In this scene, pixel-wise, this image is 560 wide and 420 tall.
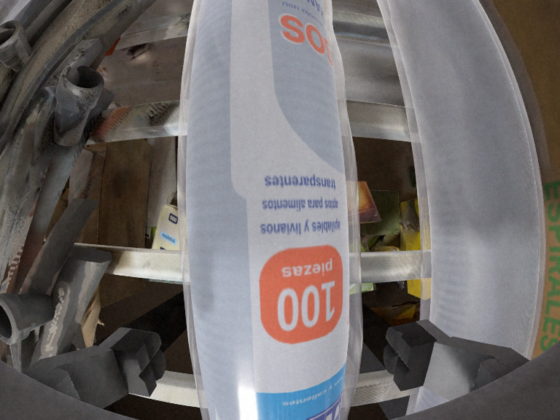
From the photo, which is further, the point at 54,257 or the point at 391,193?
the point at 391,193

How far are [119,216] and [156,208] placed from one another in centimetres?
15.4

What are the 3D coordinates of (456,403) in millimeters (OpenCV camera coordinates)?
(29, 32, 27)

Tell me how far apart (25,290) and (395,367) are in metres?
0.203

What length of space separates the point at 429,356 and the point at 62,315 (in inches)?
8.04

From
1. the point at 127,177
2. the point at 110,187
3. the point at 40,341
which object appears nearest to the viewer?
the point at 40,341

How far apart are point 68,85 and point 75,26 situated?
0.071 meters

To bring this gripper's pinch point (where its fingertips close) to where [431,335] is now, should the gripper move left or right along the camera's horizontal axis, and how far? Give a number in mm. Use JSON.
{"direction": "right", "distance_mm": 49}

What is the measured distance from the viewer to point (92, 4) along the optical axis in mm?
113

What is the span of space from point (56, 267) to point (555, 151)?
1.019 ft

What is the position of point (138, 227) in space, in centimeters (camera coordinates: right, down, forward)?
(-40.2, 4.9, 65.9)

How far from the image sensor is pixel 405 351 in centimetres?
6.3

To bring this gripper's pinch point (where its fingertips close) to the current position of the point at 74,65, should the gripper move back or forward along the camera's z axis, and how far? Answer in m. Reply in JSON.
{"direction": "forward", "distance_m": 0.022}

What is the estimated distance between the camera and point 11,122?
8.1 centimetres

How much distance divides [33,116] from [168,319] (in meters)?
1.173

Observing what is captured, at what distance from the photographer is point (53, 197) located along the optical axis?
144mm

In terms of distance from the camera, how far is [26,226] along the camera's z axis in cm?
11.5

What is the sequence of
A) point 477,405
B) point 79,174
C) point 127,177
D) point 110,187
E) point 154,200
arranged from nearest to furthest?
point 477,405, point 79,174, point 110,187, point 127,177, point 154,200

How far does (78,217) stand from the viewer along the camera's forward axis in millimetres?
130

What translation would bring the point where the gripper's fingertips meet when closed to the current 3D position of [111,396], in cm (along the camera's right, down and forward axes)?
(-5.0, 0.9, -2.5)

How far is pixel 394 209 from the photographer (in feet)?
2.112

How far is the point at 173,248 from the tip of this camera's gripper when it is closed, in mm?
617

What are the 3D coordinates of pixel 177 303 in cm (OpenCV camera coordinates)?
(-57.0, 52.1, 130.1)

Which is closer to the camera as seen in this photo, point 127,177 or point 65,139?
point 65,139

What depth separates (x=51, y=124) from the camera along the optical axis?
108 mm

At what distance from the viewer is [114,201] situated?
535mm

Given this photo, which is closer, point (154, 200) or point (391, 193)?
point (391, 193)
